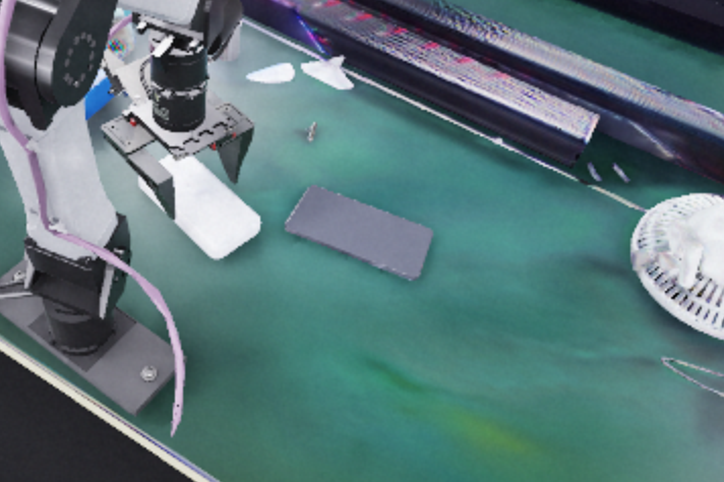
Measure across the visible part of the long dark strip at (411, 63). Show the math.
True size ≈ 7.7 cm
Edge pixels: (400, 88), (423, 38)
Apparent size = sqrt((423 - 400)^2 + (88 - 38)^2) = 55 px
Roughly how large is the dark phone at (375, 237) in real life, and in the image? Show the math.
True size ≈ 16.6 cm
Edge pixels: (295, 206), (425, 256)
Apparent size = sqrt((425 - 295)^2 + (256 - 206)^2) = 139 px
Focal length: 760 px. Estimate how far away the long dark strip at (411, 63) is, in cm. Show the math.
Distance from the camera = focal length * true size / apparent size = 760 * 7.7 / 55 = 106.4 cm
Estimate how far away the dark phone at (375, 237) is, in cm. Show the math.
Distance from the camera = focal length * true size / apparent size = 760 * 16.6 / 139 = 90.8 cm
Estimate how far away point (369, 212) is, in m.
0.927
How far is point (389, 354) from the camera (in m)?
0.817
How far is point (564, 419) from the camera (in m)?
0.794
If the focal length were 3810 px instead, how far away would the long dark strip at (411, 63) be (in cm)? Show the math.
Distance from the camera = focal length * true size / apparent size = 3810 * 7.7 / 55 = 533.4 cm
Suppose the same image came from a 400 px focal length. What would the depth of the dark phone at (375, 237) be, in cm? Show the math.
Distance from the camera = focal length * true size / apparent size = 400 * 16.6 / 139 = 47.8 cm
